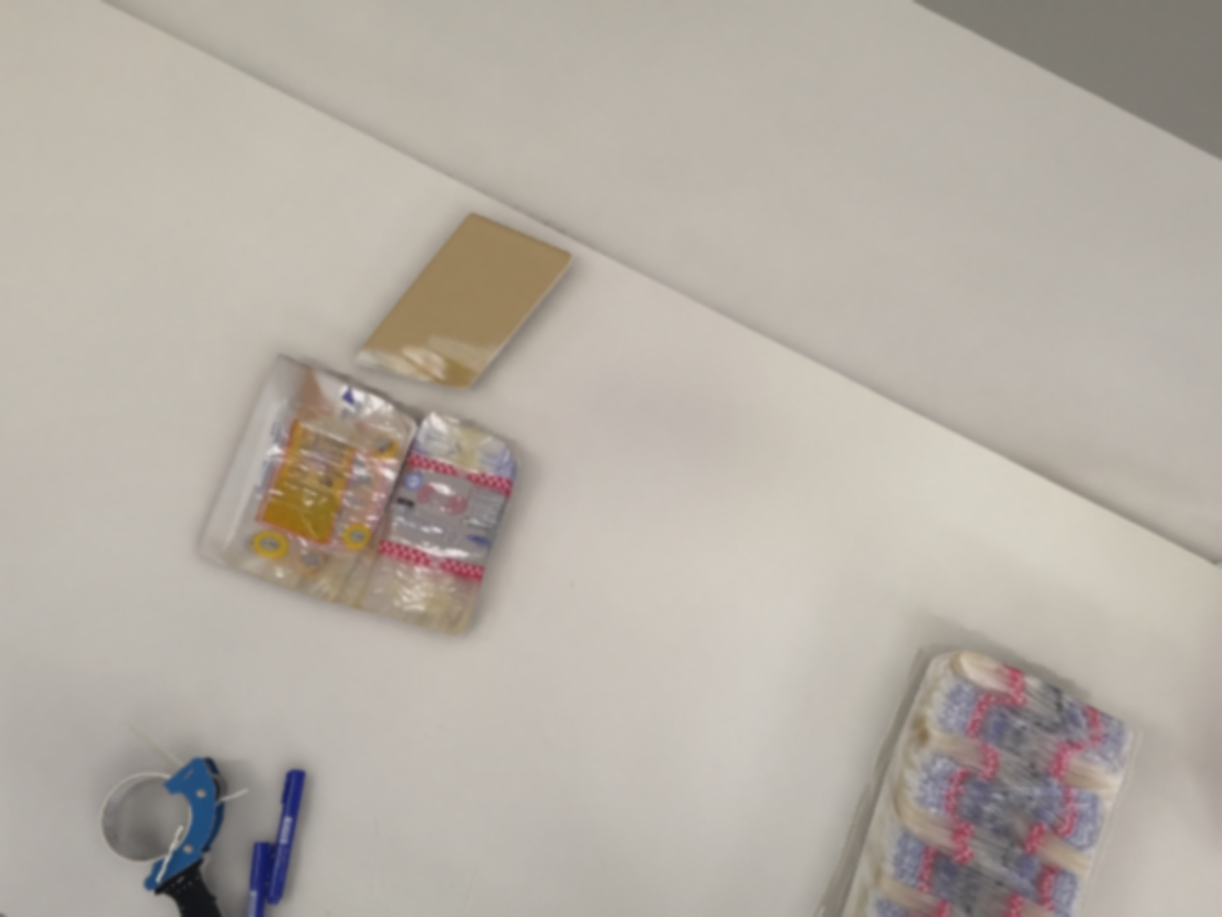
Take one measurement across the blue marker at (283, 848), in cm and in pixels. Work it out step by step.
Real size ≈ 9.2 cm
Opposite edges: (272, 903), (291, 810)
Apparent size = sqrt((291 - 272)^2 + (903 - 810)^2) = 95 px
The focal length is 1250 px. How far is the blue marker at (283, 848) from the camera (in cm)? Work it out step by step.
Distance from the camera = focal length * real size / apparent size = 1250 * 9.2 / 95 = 121.1 cm
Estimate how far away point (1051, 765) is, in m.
1.31
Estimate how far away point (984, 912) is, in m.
1.27
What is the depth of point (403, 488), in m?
1.36
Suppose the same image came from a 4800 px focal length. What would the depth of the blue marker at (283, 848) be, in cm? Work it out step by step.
Distance from the camera = focal length * real size / apparent size = 4800 * 9.2 / 95 = 464.8 cm
